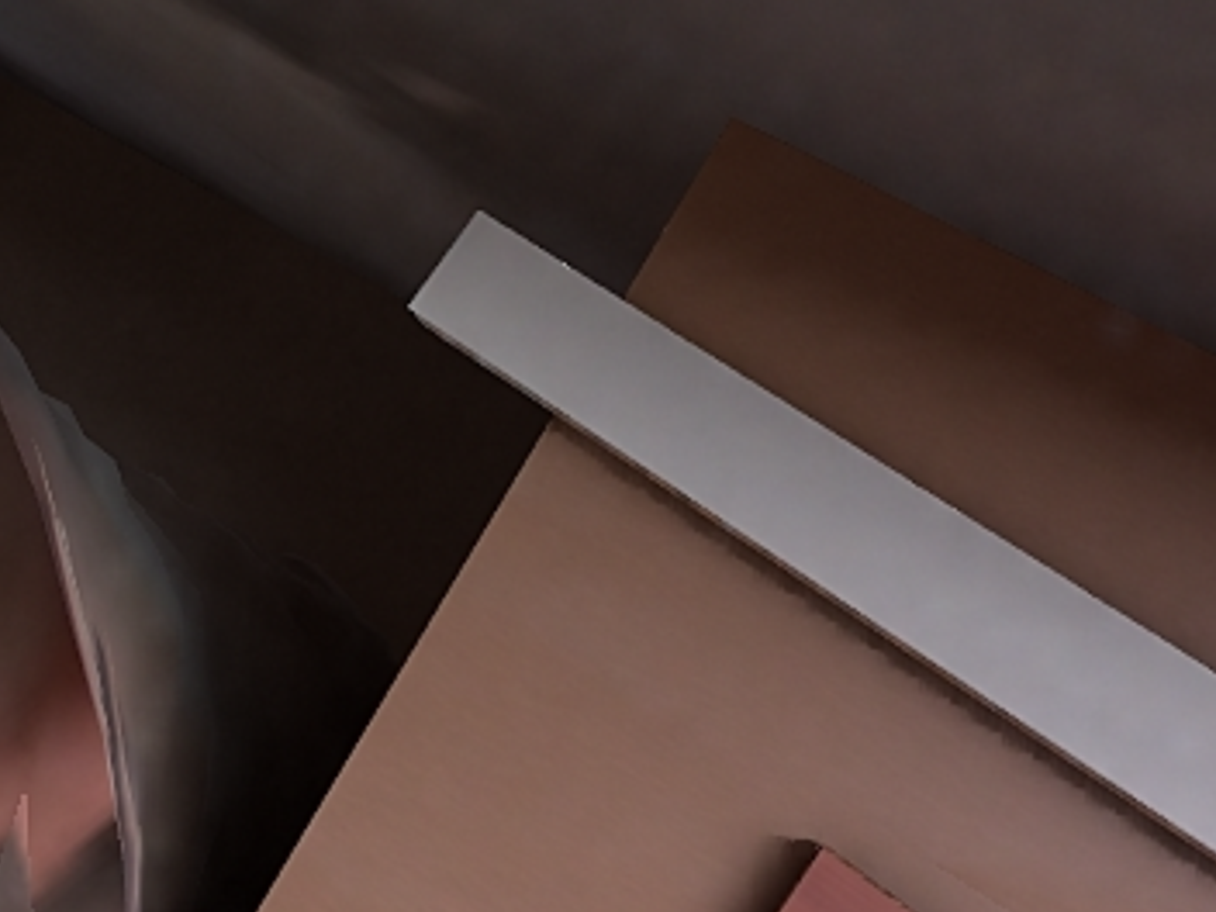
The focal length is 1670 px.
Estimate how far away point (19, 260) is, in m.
1.52
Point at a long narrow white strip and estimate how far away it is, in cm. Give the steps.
Location: (1152, 754)
Edge pixels: (847, 611), (927, 491)
Size in pixels = sqrt((927 - 847)**2 + (611 - 491)**2) = 144 px
True size ~ 3.9 cm
Distance = focal length * true size / size in pixels = 1670 * 3.9 / 144 = 45.2 cm
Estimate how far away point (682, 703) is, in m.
0.47
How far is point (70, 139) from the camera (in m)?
1.55
